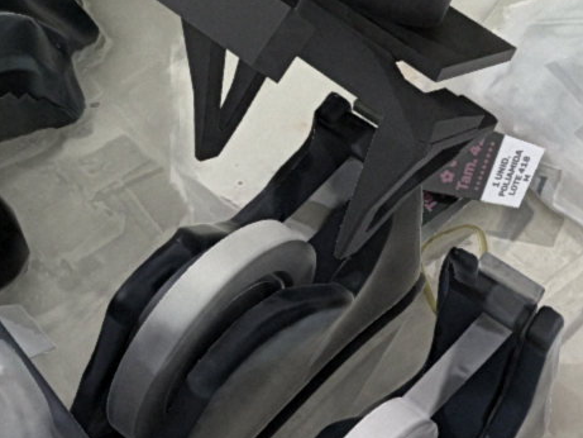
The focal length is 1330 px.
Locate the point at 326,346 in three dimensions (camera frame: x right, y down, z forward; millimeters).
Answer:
(16, 58, 601)

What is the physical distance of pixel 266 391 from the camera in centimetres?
56.3

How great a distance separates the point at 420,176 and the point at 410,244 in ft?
0.275

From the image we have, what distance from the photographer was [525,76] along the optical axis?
705 mm

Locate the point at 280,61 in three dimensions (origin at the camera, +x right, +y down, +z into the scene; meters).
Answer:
(-0.004, -0.051, 0.427)

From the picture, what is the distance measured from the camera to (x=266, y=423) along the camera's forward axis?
597 mm

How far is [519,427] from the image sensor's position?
0.537m

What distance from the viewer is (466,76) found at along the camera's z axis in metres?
0.710

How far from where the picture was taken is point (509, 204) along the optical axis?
25.73 inches

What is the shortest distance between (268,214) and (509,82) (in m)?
0.176

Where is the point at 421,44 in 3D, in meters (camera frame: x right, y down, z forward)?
(0.046, -0.062, 0.469)

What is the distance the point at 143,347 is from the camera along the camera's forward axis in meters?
0.495

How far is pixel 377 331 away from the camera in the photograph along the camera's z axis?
2.070ft

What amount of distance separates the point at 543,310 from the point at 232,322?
0.409 feet

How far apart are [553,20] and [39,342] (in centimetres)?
33.0

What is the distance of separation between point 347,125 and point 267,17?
0.528 ft

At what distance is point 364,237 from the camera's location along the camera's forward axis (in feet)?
1.747
